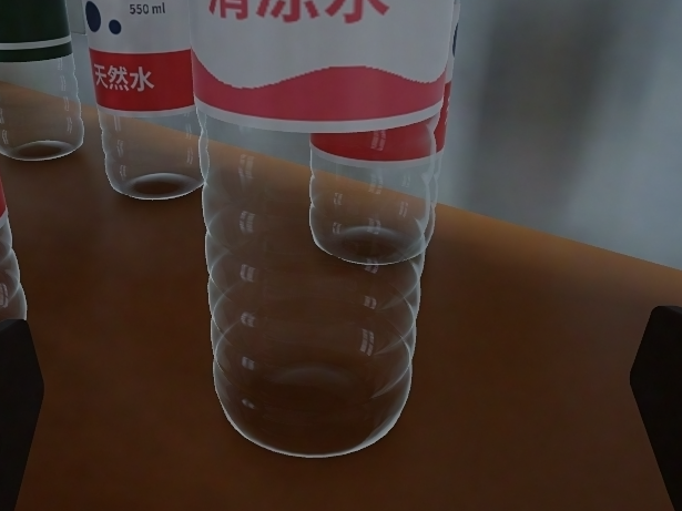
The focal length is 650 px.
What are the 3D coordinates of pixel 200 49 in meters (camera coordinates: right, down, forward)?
(-0.034, -0.049, 0.153)

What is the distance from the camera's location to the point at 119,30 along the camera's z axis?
0.33m

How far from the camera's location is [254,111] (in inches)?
5.80

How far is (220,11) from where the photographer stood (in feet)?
0.47

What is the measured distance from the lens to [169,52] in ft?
1.11

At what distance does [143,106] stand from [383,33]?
239 mm

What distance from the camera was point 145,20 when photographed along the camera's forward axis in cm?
32.7

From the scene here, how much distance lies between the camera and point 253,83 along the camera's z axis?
144mm

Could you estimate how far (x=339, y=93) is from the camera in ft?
0.47

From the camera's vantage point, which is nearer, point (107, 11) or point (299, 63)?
point (299, 63)

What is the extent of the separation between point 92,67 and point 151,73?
0.127 ft

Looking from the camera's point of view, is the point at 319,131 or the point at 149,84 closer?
the point at 319,131

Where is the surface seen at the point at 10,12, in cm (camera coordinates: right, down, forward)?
(-20.4, -15.0, 38.4)

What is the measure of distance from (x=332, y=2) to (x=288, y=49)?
0.01m

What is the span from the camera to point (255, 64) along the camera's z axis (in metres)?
0.14

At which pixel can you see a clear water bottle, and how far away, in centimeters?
(301, 122), 14.6 centimeters

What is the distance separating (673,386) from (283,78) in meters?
0.10
